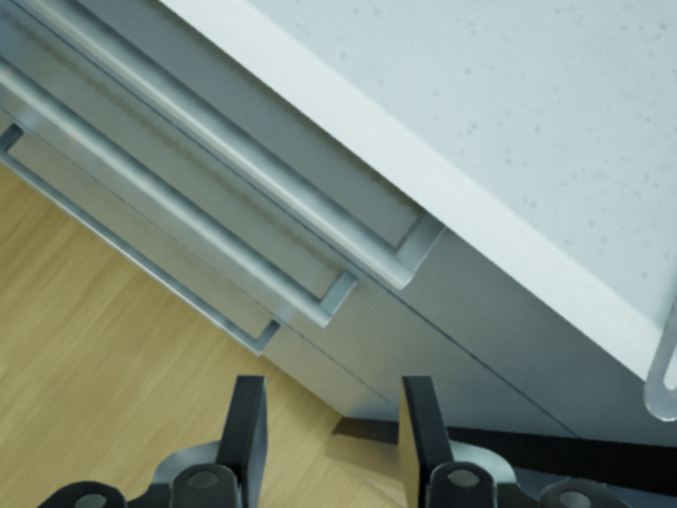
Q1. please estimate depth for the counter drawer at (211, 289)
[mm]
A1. 838 mm

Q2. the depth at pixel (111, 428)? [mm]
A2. 1040 mm

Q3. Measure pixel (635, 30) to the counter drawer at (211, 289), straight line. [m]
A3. 0.637 m

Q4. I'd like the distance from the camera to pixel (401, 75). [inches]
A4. 9.4 in

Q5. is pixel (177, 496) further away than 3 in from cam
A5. yes

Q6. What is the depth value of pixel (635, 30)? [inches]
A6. 10.4 in

